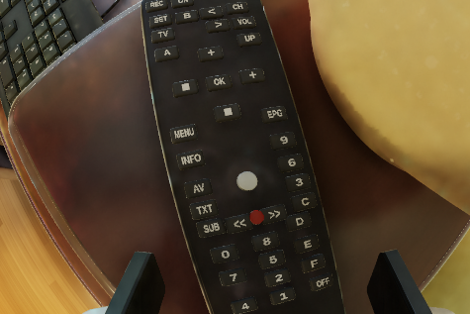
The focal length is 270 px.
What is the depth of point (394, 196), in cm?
13.4
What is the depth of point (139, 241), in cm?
10.9
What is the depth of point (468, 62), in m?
0.027
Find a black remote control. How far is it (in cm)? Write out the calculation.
Pixel: (261, 291)
Edge pixels: (170, 186), (307, 150)
Span in the image = sqrt((307 - 170)**2 + (186 - 150)**2) = 142 px
Actual span ~ 5.1 cm
Depth = focal length * actual span / span in the image = 270 * 5.1 / 142 = 9.7 cm
